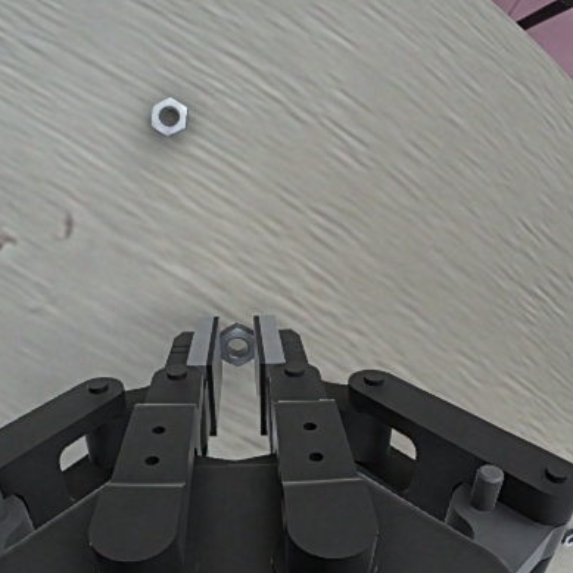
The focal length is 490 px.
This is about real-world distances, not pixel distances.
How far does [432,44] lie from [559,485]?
0.156 meters

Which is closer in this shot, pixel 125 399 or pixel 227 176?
pixel 125 399

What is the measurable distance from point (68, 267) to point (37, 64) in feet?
0.261

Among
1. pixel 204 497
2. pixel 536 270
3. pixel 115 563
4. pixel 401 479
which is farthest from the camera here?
pixel 536 270

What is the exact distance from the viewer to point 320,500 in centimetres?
6.4

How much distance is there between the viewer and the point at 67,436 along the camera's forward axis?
0.091 m

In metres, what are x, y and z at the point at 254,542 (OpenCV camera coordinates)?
(-0.004, 0.038, 0.066)

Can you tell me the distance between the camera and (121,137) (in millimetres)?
166

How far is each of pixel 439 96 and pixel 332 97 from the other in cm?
4.2

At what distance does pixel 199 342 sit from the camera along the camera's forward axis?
0.134 meters

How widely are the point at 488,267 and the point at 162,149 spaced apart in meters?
0.137

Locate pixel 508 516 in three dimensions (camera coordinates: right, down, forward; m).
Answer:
(0.041, 0.041, 0.077)

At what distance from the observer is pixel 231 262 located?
7.24 inches

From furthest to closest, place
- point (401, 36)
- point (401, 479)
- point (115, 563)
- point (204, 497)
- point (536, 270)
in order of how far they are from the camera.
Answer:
point (536, 270) > point (401, 36) > point (401, 479) > point (204, 497) > point (115, 563)

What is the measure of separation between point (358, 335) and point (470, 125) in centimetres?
9.5

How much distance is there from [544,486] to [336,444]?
38 mm

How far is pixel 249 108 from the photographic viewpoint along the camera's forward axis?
167 millimetres

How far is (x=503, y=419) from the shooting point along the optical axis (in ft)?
0.721

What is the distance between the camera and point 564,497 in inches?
2.76

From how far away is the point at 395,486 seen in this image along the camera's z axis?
0.339 feet

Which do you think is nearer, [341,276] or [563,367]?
[341,276]

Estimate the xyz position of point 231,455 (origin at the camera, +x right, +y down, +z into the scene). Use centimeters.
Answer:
(-2.4, 7.6, 21.0)

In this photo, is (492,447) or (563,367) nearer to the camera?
(492,447)
